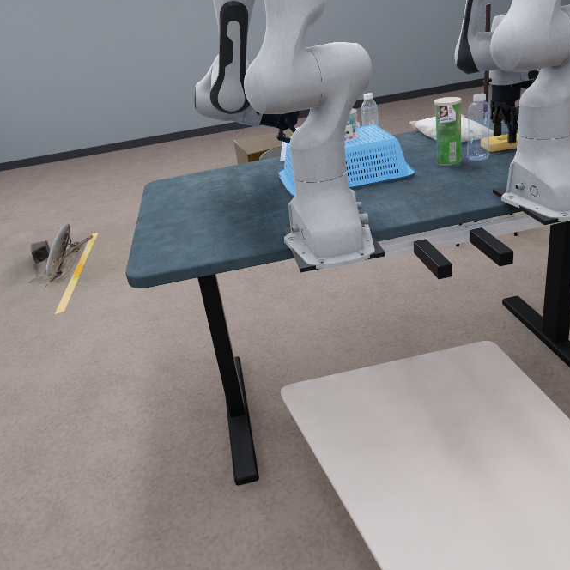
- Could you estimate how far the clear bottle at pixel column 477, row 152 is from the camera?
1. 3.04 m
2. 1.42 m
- 2. 1.42 m
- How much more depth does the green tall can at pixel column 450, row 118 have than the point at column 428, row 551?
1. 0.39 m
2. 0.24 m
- 2. 0.24 m
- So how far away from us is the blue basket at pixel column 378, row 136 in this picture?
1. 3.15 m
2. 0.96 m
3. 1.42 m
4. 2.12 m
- 3. 1.42 m
